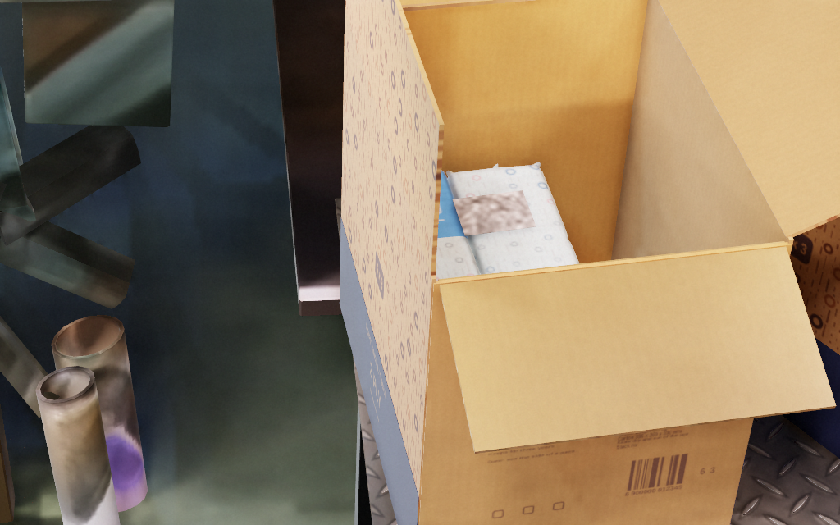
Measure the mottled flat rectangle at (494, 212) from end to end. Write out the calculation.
Real size ≈ 6.2 cm
Endpoints: (458, 217), (529, 208)
Size in pixels = √((529 − 458)² + (217 − 208)²) = 72 px
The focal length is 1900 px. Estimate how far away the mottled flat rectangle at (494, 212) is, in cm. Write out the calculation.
Depth = focal length × real size ÷ size in pixels = 1900 × 6.2 ÷ 72 = 163.6 cm
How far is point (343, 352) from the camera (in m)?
2.363
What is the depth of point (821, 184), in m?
1.349
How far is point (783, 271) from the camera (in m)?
1.317
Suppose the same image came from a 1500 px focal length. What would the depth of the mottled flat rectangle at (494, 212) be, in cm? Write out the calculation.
Depth = focal length × real size ÷ size in pixels = 1500 × 6.2 ÷ 72 = 129.2 cm
